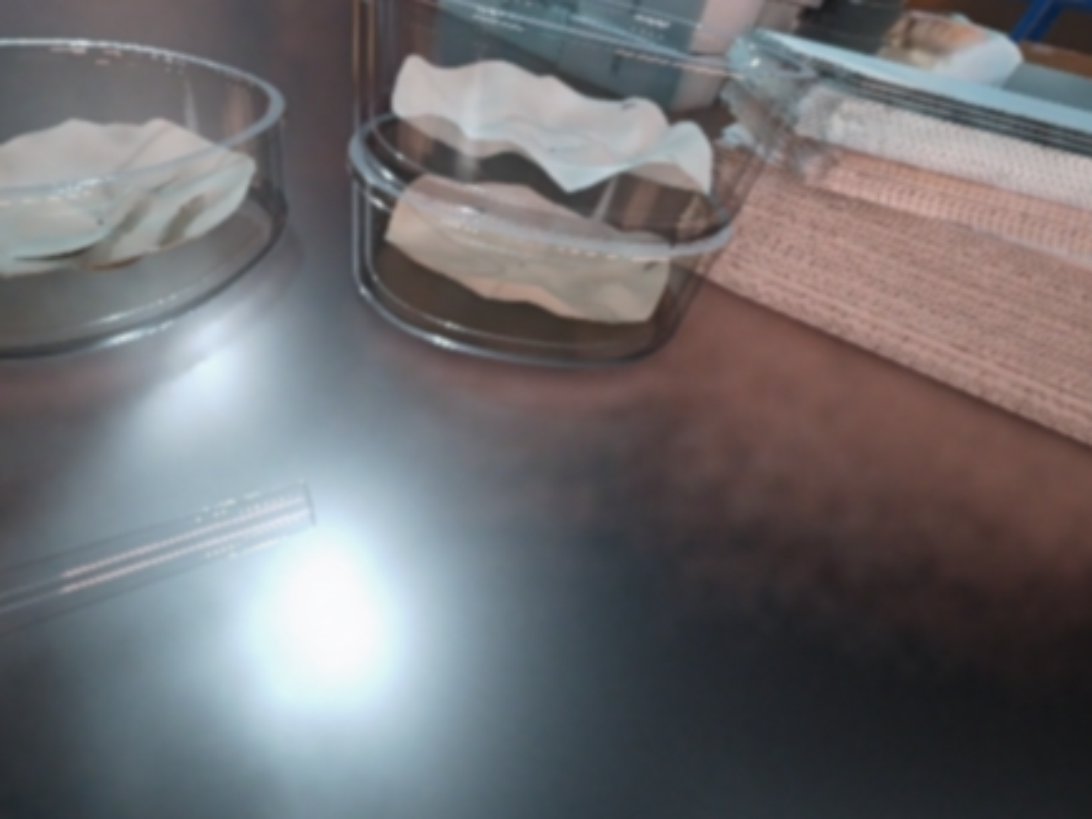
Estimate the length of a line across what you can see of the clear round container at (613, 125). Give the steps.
Real size ≈ 13.6 cm
Edges: (354, 61), (765, 163)
Size in pixels = √((765 - 354)² + (163 - 61)²) = 423 px
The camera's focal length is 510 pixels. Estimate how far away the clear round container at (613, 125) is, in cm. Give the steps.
Distance from the camera = focal length × real size / size in pixels = 510 × 13.6 / 423 = 16.4 cm
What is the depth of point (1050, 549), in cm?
18.8
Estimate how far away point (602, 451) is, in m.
0.182
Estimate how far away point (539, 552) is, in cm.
14.8
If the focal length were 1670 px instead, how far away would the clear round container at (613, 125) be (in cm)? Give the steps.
Distance from the camera = focal length × real size / size in pixels = 1670 × 13.6 / 423 = 53.7 cm
